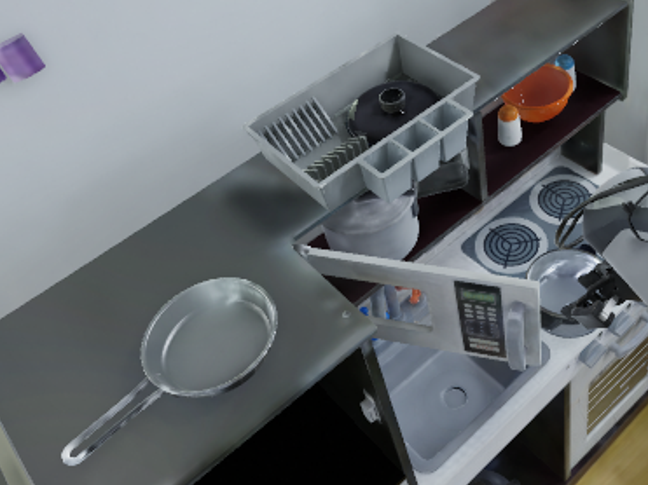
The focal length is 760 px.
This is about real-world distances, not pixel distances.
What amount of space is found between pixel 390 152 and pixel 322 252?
12.9cm

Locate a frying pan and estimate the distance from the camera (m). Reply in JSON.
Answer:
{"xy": [220, 328], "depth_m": 0.759}

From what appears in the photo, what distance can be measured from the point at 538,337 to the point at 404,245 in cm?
22.7

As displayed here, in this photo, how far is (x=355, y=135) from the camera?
0.884 m

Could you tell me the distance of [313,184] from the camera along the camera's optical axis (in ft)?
2.572

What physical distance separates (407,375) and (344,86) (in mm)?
480

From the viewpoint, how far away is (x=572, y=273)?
113.6 centimetres

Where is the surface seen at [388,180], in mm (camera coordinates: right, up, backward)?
(68, 64, -784)

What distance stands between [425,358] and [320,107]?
1.538 feet

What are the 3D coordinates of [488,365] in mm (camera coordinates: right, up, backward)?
(252, -187, -1158)

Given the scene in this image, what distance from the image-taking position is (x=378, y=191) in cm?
81.3

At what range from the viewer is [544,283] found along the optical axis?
3.740 feet

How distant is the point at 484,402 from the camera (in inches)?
44.13

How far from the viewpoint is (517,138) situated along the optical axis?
3.441 ft

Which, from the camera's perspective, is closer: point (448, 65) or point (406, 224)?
point (448, 65)

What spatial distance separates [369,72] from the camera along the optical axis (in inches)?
36.60

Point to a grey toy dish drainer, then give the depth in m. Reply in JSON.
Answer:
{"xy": [285, 142], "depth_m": 0.886}
